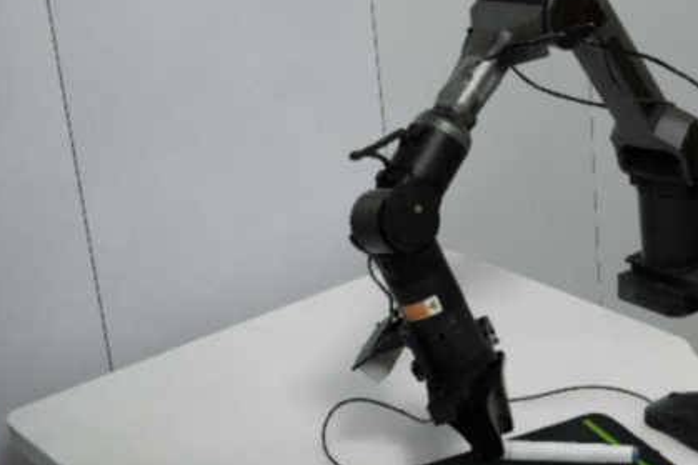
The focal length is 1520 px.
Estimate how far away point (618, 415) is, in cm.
144.8
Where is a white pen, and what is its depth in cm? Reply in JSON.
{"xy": [560, 455], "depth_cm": 136.3}
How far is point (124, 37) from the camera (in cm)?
159.3
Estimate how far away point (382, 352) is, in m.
1.350
